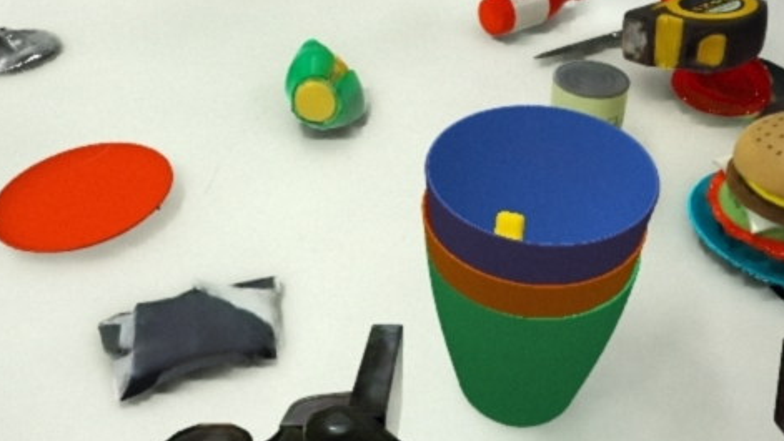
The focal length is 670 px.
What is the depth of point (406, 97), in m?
0.481
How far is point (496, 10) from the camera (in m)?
0.540
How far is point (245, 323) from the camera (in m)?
0.304
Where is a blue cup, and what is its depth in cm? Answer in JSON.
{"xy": [576, 188], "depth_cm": 26.4}
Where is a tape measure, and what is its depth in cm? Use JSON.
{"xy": [731, 39], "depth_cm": 43.1}
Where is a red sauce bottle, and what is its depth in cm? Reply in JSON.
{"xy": [501, 12], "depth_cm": 53.8}
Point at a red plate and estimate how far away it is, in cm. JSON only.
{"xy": [82, 198], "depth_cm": 37.9}
